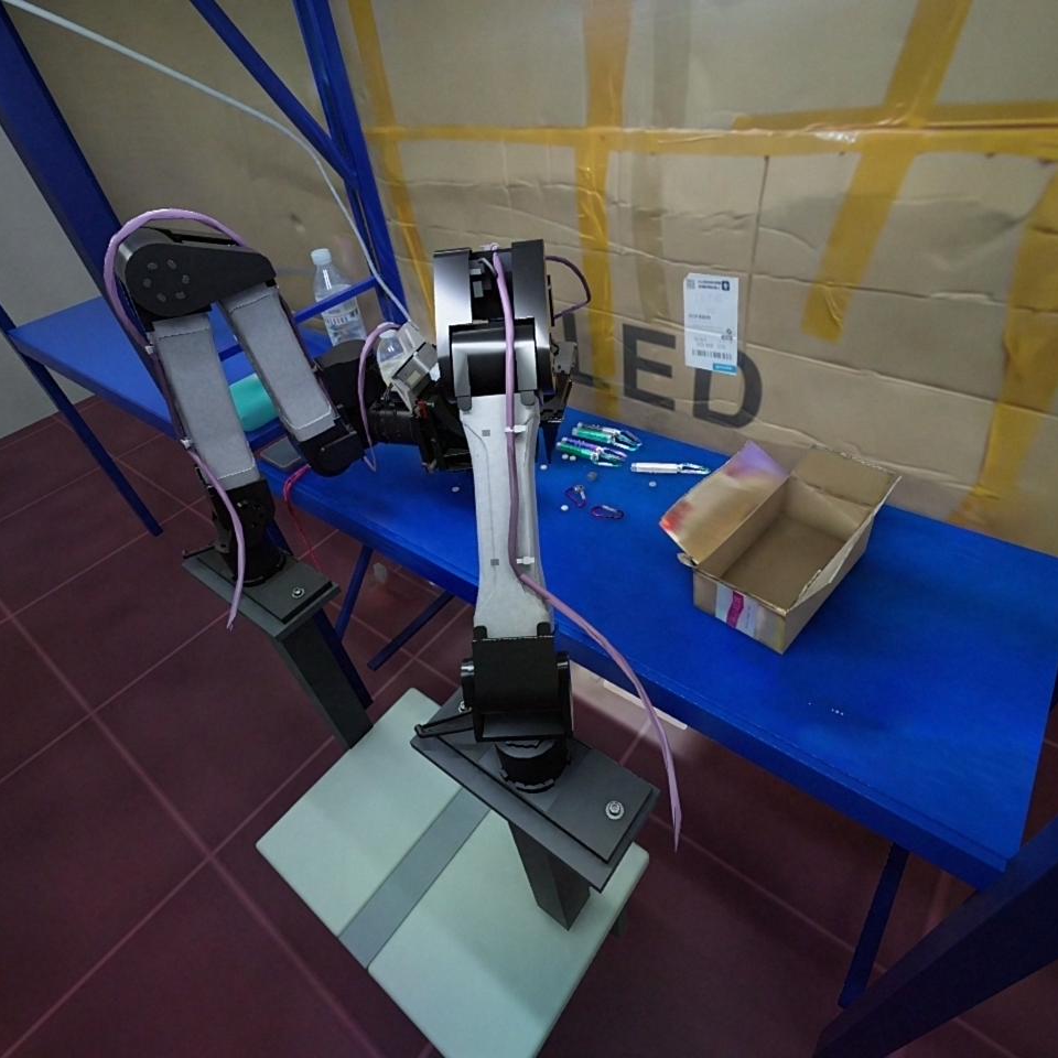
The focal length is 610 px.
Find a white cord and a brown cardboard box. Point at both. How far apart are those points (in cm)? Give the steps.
White cord: pixel (126, 50), depth: about 69.3 cm
Brown cardboard box: pixel (772, 519), depth: about 77.5 cm
Gap in the image plane: about 92.8 cm
Depth gap = 77.5 - 69.3 = 8.2 cm
Straight-line distance = sqrt(gap in the image plane^2 + depth gap^2) = sqrt(92.8^2 + 8.2^2) = 93.2 cm
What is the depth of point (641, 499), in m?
0.849
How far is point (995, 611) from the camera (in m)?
0.654
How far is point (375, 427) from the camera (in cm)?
76.5
